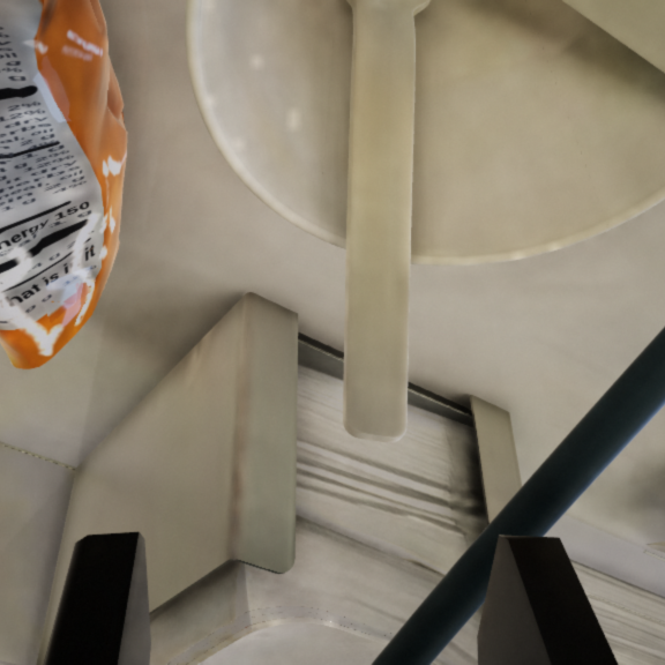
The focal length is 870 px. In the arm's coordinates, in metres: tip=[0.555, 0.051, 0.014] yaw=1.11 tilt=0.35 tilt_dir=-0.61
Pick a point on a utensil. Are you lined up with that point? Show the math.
Utensil: pixel (376, 353)
Spot straight below the gripper: (306, 73)
Gap right in the picture ≈ 0.012 m
Gap up in the picture ≈ -0.011 m
Picture right, in the arm's axes = (cos(yaw), sin(yaw)) = (cos(1.11), sin(1.11)) = (0.445, 0.896)
Picture up, in the arm's axes = (-sin(yaw), cos(yaw)) = (-0.896, 0.445)
Move = gap right × picture right + gap up × picture up = 0.012 × (0.445, 0.896) + (-0.011) × (-0.896, 0.445) = (0.015, 0.006) m
New position = tip + move = (0.555, 0.051) + (0.015, 0.006) = (0.570, 0.057) m
Length of the move = √(0.015² + 0.006²) = 0.016 m
Lined up (within 0.02 m)? 0.016 < 0.02, so yes
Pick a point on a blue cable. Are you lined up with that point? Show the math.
Blue cable: pixel (642, 402)
Spot straight below the gripper: (306, 73)
Gap right in the picture ≈ 0.056 m
Gap up in the picture ≈ -0.019 m
Picture right, in the arm's axes = (cos(yaw), sin(yaw)) = (cos(1.11), sin(1.11)) = (0.445, 0.896)
Picture up, in the arm's axes = (-sin(yaw), cos(yaw)) = (-0.896, 0.445)
Move = gap right × picture right + gap up × picture up = 0.056 × (0.445, 0.896) + (-0.019) × (-0.896, 0.445) = (0.042, 0.042) m
New position = tip + move = (0.555, 0.051) + (0.042, 0.042) = (0.597, 0.093) m
Length of the move = √(0.042² + 0.042²) = 0.059 m
Lined up (within 0.02 m)? 0.059 ≥ 0.02, so no
